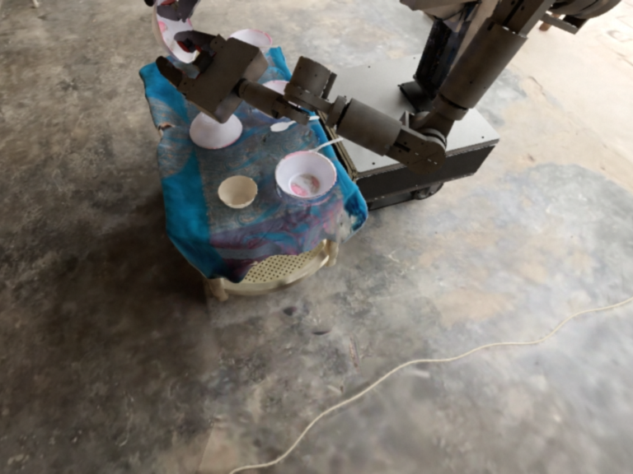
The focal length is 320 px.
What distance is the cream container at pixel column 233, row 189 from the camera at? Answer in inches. 32.4 inches
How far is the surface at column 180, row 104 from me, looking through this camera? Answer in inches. 39.4 inches
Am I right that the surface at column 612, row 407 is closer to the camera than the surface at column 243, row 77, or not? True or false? false
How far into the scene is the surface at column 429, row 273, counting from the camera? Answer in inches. 51.5 inches
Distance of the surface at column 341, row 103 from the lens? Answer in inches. 23.7 inches
